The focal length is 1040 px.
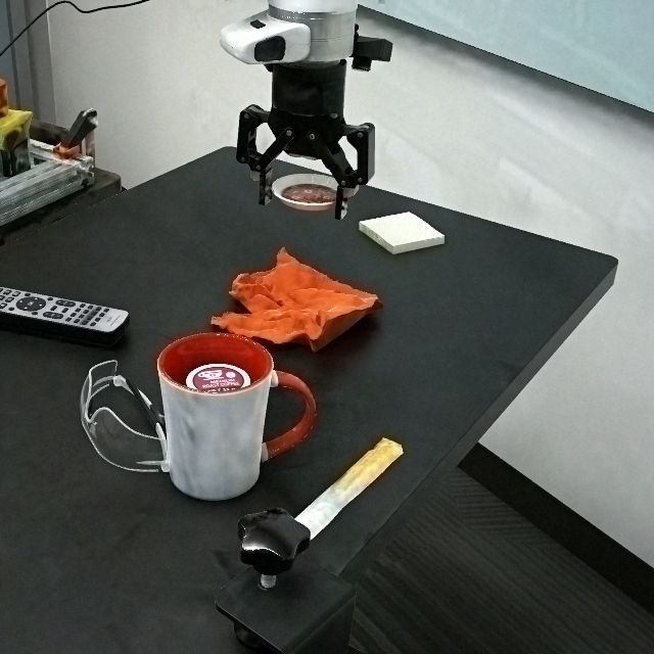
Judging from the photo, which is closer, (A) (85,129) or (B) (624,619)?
(A) (85,129)

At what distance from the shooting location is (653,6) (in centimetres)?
149.4

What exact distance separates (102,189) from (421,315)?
559 millimetres

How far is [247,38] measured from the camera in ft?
3.221

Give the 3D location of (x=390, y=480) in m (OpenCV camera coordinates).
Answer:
(0.054, 0.129, 0.874)

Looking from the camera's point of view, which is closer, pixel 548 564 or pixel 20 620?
pixel 20 620

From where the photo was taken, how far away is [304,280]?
44.32 inches

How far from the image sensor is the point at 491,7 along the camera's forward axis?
68.60 inches

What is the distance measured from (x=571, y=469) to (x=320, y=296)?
3.319 feet

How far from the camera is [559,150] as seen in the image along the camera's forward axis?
5.746ft

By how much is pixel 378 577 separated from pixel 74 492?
3.875ft

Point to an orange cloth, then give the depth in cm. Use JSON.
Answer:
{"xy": [312, 309], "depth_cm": 108.4}

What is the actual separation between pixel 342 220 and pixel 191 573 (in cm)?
65.9

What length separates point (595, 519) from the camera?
75.89 inches

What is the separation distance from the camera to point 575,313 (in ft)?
3.817

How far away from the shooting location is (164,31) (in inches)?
106.82

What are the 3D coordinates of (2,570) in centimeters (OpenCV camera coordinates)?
(-23.6, 17.7, 75.6)

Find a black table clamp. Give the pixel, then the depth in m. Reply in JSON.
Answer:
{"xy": [262, 597], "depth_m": 0.687}

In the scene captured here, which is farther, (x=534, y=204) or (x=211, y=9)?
(x=211, y=9)

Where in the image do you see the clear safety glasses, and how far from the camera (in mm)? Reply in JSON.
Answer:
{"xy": [133, 447], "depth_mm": 854}
